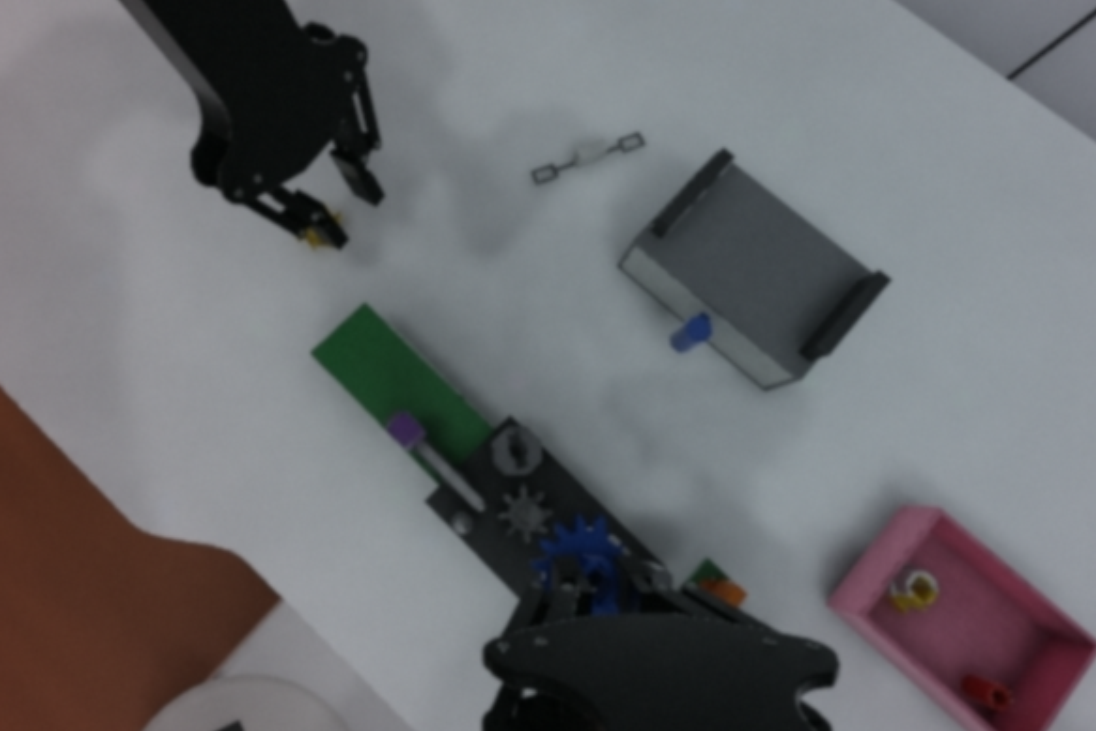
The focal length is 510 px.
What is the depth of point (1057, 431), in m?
0.299
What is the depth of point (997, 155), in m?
0.330
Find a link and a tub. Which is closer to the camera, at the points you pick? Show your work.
Link: at (596, 151), depth ≈ 31.3 cm
Tub: at (1006, 622), depth ≈ 27.5 cm
Compare the depths: 27.5 < 31.3
Closer: tub
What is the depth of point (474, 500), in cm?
23.1
